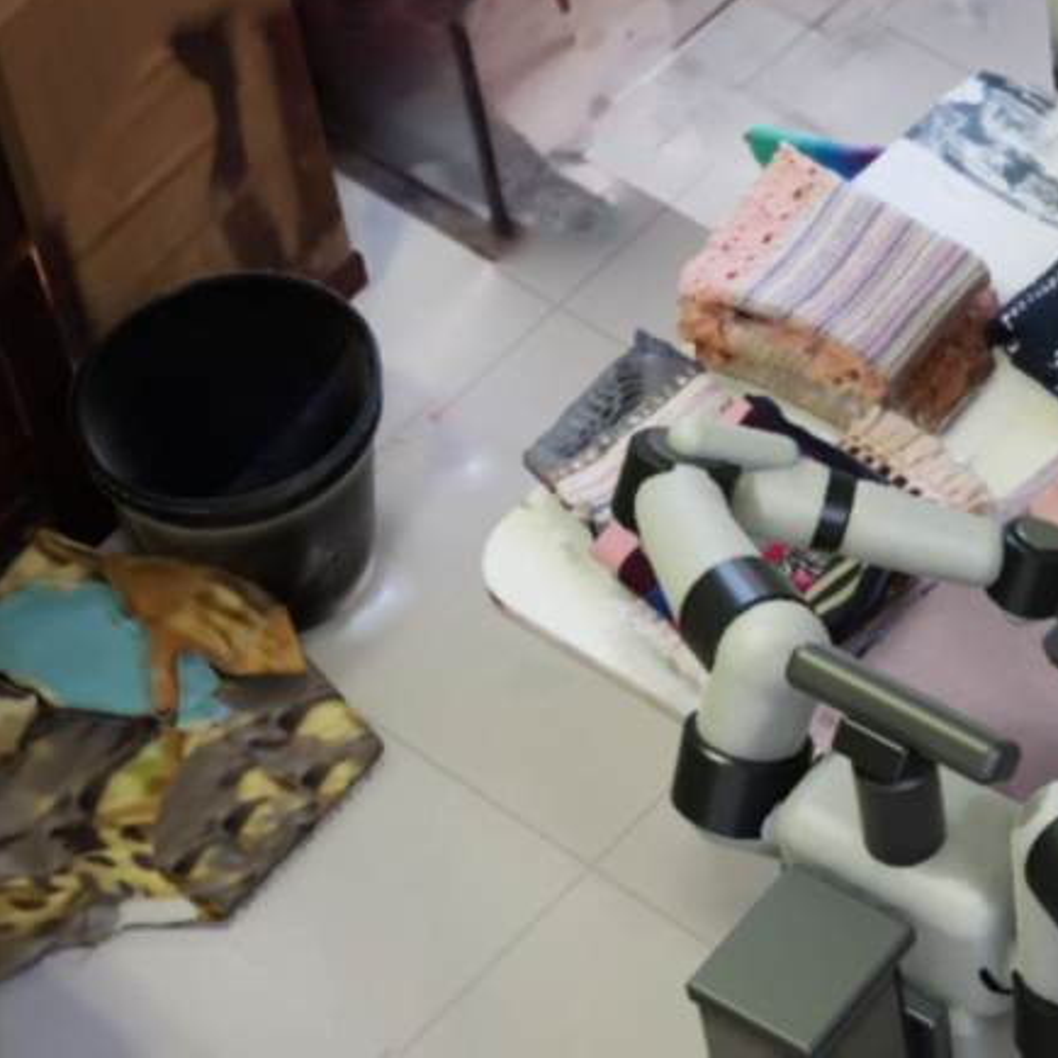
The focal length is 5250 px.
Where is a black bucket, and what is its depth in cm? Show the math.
Pixel: (283, 490)
Endpoints: (218, 571), (232, 270)
Apparent span = sqrt((232 - 218)^2 + (571 - 270)^2) = 301 px
Actual span ≈ 32.1 cm
Depth = focal length * actual span / apparent span = 5250 * 32.1 / 301 = 559.9 cm
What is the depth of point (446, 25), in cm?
558.2
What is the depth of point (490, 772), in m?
5.31
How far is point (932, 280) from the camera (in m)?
4.56
